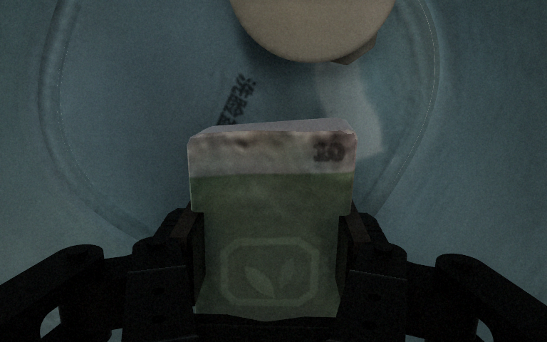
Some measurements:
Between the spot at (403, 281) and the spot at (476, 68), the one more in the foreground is the spot at (403, 281).
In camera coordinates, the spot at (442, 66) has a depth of 0.182 m.
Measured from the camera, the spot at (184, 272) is 0.091 m away.
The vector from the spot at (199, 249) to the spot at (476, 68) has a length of 0.124 m.
